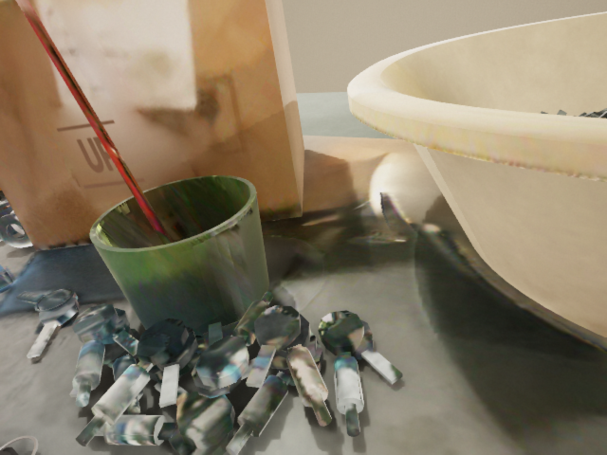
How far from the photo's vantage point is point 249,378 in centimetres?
15.6

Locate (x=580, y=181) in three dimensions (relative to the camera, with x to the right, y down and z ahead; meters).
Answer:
(0.082, -0.014, 0.114)

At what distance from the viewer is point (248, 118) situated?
0.282m

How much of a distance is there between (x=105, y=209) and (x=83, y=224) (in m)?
0.026

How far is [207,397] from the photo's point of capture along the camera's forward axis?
162mm

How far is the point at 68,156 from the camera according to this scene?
29.6cm

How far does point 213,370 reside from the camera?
0.527 ft

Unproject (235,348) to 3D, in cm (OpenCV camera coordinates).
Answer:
(-3.0, 5.3, 17.0)

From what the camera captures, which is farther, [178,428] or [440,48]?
[440,48]

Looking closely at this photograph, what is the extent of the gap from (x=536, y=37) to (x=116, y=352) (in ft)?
1.362

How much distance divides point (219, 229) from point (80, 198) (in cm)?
19.2

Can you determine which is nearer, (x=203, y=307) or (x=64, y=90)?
(x=203, y=307)

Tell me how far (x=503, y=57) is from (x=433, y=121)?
28.9cm

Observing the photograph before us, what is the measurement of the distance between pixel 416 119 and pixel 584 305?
4.43 inches

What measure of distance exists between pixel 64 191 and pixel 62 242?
50mm

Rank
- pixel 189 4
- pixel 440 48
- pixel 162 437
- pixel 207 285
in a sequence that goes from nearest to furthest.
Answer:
pixel 162 437, pixel 207 285, pixel 189 4, pixel 440 48

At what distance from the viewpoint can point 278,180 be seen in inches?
11.99

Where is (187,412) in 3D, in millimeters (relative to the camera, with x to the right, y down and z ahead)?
(-47, 75, 157)

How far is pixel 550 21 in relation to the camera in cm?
35.3

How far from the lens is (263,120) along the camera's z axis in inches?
11.11

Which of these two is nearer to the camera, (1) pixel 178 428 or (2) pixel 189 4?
(1) pixel 178 428

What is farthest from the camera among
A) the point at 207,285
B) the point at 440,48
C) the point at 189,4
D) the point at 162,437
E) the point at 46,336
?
the point at 440,48

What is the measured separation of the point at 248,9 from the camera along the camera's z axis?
0.249m
